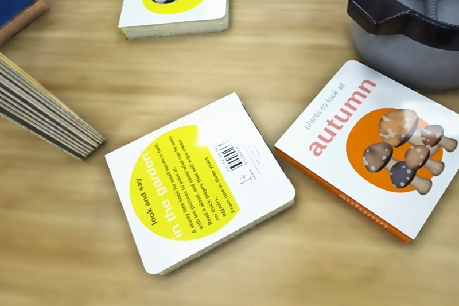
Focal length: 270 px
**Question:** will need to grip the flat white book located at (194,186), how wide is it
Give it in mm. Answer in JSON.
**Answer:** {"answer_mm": 99}

